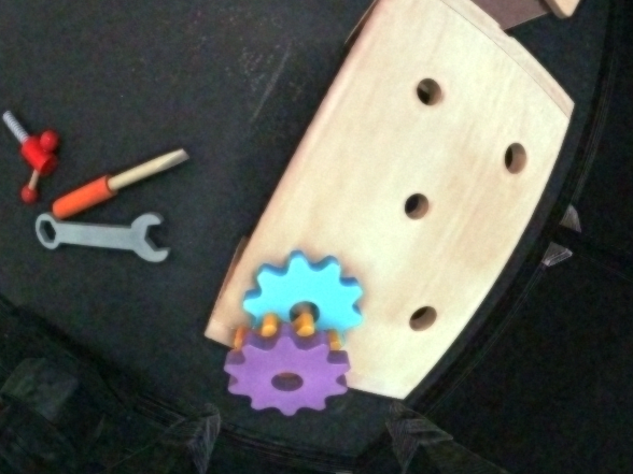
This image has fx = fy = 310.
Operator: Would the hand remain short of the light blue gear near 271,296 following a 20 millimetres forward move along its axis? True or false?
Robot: true
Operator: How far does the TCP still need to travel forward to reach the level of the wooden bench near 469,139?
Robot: 5 centimetres
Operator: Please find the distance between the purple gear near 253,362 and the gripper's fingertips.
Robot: 3 centimetres
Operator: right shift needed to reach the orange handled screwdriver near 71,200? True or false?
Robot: false
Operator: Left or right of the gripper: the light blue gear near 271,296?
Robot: left
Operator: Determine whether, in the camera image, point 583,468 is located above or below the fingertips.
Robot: below
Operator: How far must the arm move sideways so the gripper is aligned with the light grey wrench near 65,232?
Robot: left 23 centimetres
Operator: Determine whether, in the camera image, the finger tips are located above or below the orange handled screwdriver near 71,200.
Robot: below
